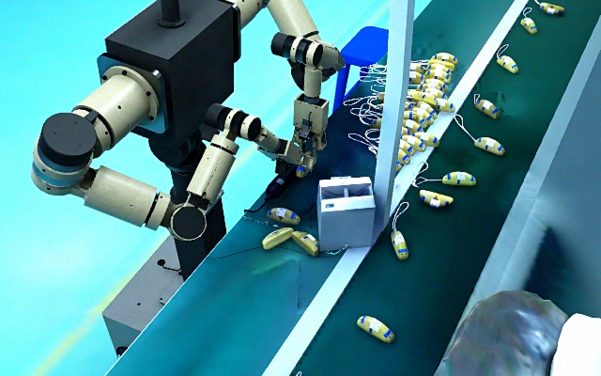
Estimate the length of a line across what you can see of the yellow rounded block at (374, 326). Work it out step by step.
Physical size ≈ 9.0 cm
Edge pixels: (360, 317), (393, 340)
Size in pixels = sqrt((393 - 360)^2 + (340 - 317)^2) = 40 px
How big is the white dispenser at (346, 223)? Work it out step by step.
Physical size ≈ 18.5 cm
Edge pixels: (344, 176), (348, 249)
Size in pixels = sqrt((348 - 344)^2 + (249 - 176)^2) = 73 px
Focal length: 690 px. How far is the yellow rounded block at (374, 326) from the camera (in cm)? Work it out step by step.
Depth = focal length * physical size / size in pixels = 690 * 9.0 / 40 = 155.2 cm
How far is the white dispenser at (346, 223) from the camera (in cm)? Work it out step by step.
Depth = focal length * physical size / size in pixels = 690 * 18.5 / 73 = 174.9 cm
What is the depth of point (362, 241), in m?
1.760
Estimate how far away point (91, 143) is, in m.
1.416
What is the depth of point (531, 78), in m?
2.354
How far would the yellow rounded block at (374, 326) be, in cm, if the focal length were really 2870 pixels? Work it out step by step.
Depth = focal length * physical size / size in pixels = 2870 * 9.0 / 40 = 645.8 cm
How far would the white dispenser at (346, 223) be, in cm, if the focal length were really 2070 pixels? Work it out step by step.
Depth = focal length * physical size / size in pixels = 2070 * 18.5 / 73 = 524.6 cm
